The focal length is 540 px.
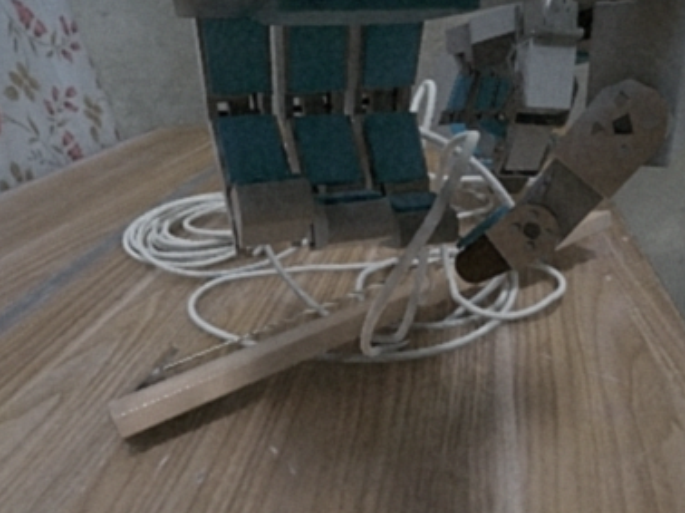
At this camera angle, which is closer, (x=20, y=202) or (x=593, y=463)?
(x=593, y=463)

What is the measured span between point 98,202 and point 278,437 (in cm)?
50.6

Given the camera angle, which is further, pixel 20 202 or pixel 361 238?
pixel 20 202

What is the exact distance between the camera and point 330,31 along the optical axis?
224 mm

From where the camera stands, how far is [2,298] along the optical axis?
0.45m

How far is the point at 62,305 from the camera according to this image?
43.1cm

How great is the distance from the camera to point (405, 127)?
0.25 m

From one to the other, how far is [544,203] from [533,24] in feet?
0.80

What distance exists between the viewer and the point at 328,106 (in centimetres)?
25.2

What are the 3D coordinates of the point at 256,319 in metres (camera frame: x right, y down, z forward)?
(-0.057, 0.046, 0.379)

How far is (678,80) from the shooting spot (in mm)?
143

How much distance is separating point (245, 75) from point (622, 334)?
0.25 metres

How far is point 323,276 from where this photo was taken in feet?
1.42

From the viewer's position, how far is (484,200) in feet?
1.81

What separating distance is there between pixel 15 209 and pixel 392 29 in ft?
1.98

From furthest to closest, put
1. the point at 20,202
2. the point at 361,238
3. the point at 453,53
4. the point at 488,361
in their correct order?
the point at 20,202, the point at 453,53, the point at 488,361, the point at 361,238

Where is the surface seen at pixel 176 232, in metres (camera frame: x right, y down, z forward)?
(-0.159, -0.018, 0.557)
